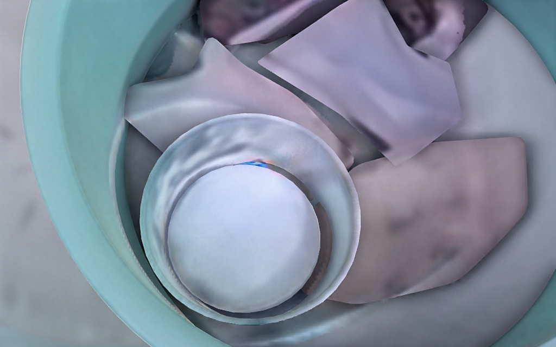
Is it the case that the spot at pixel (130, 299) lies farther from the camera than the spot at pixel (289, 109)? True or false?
False.
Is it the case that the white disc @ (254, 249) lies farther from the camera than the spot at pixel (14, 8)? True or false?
False.
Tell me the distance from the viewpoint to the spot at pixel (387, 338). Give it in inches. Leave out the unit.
24.5
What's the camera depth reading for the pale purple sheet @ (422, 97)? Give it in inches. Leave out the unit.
25.0
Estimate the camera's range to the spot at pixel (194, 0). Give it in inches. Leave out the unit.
26.5
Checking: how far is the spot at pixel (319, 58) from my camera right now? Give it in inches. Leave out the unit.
24.8
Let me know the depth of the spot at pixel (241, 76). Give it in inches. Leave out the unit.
25.0
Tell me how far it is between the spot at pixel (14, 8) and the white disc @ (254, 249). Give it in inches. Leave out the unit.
14.6
